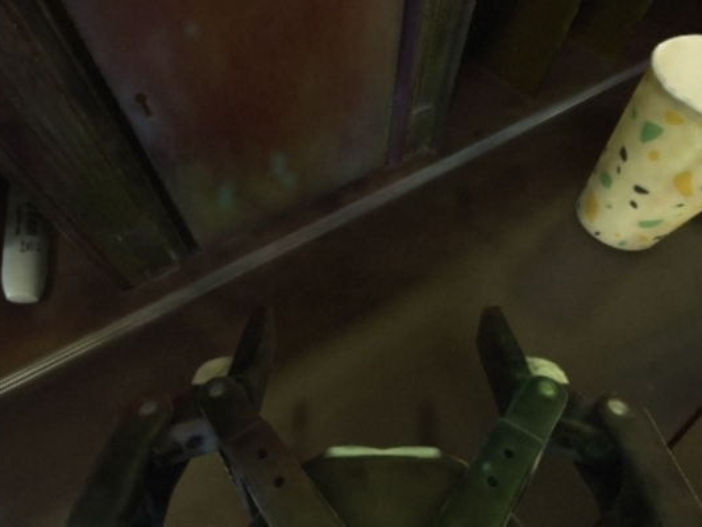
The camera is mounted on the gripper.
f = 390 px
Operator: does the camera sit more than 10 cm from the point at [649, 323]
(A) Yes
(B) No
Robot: A
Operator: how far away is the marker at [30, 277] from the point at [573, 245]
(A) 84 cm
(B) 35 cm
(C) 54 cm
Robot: B
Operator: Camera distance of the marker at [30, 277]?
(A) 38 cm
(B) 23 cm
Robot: B
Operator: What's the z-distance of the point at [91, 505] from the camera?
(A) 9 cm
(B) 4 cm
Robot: A
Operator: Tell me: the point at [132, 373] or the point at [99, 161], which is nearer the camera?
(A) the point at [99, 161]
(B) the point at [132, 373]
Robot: A
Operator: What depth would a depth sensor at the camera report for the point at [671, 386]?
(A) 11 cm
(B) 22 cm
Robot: B
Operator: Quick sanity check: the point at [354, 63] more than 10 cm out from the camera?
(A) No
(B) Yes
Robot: B
